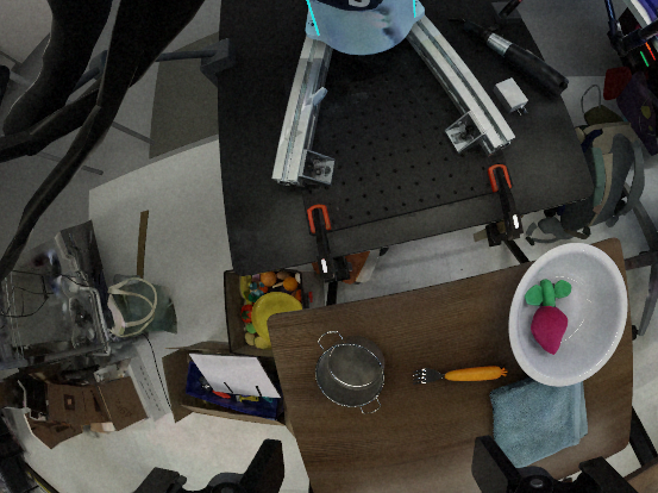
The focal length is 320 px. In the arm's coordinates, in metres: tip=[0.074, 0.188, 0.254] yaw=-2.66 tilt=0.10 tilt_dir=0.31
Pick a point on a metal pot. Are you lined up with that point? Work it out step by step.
Metal pot: at (342, 367)
Spot straight below the gripper: (392, 321)
Offset right in the image ≈ -0.078 m
Offset up in the image ≈ -0.076 m
Image right, in the arm's axes = (cos(yaw), sin(yaw)) = (cos(-2.66), sin(-2.66)) = (-0.886, -0.463)
Image up, in the arm's axes = (-sin(yaw), cos(yaw)) = (0.463, -0.886)
Move = offset right × image right + offset up × image up = -0.078 × (-0.886, -0.463) + (-0.076) × (0.463, -0.886) = (0.034, 0.103) m
New position = tip + move = (0.074, 0.188) + (0.034, 0.103) = (0.108, 0.291) m
Distance to move = √(0.034² + 0.103²) = 0.108 m
Lined up (within 0.02 m)? 0.108 ≥ 0.02, so no
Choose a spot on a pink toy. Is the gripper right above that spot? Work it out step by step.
Pink toy: at (553, 329)
Spot straight below the gripper: (392, 321)
Offset right in the image ≈ 0.239 m
Offset up in the image ≈ -0.014 m
Image right, in the arm's axes = (cos(yaw), sin(yaw)) = (cos(-2.66), sin(-2.66)) = (-0.886, -0.463)
Image up, in the arm's axes = (-sin(yaw), cos(yaw)) = (0.463, -0.886)
Move = offset right × image right + offset up × image up = 0.239 × (-0.886, -0.463) + (-0.014) × (0.463, -0.886) = (-0.218, -0.098) m
New position = tip + move = (0.074, 0.188) + (-0.218, -0.098) = (-0.144, 0.090) m
Distance to move = √((-0.218)² + (-0.098)²) = 0.239 m
Lined up (within 0.02 m)? 0.239 ≥ 0.02, so no
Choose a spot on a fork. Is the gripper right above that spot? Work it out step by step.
Fork: at (453, 374)
Spot straight below the gripper: (392, 321)
Offset right in the image ≈ 0.095 m
Offset up in the image ≈ -0.082 m
Image right, in the arm's axes = (cos(yaw), sin(yaw)) = (cos(-2.66), sin(-2.66)) = (-0.886, -0.463)
Image up, in the arm's axes = (-sin(yaw), cos(yaw)) = (0.463, -0.886)
Move = offset right × image right + offset up × image up = 0.095 × (-0.886, -0.463) + (-0.082) × (0.463, -0.886) = (-0.122, 0.029) m
New position = tip + move = (0.074, 0.188) + (-0.122, 0.029) = (-0.048, 0.217) m
Distance to move = √((-0.122)² + 0.029²) = 0.125 m
Lined up (within 0.02 m)? 0.125 ≥ 0.02, so no
